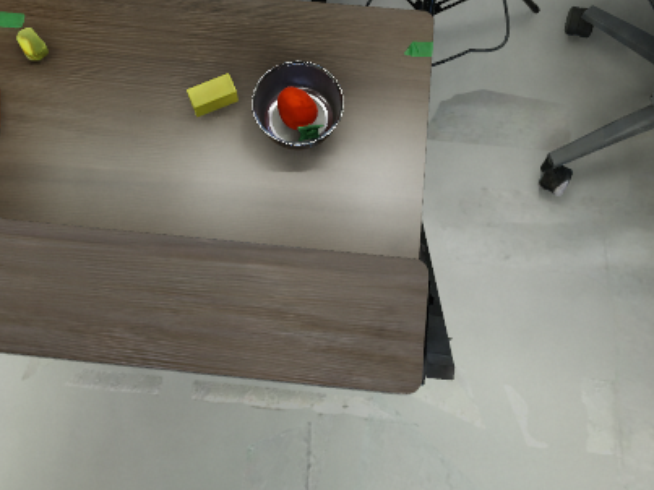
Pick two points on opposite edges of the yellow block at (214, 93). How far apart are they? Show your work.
Real size ≈ 6.1 cm
Edge pixels: (191, 103), (234, 86)
Apparent size = √((234 - 191)² + (103 - 86)²) = 46 px
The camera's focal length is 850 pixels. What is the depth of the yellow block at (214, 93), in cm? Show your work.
Distance = focal length · real size / apparent size = 850 · 6.1 / 46 = 112.7 cm
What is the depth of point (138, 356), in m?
0.910
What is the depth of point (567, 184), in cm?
179.1
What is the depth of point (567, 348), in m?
1.741
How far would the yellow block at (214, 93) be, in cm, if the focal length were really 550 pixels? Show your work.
Distance = focal length · real size / apparent size = 550 · 6.1 / 46 = 72.9 cm
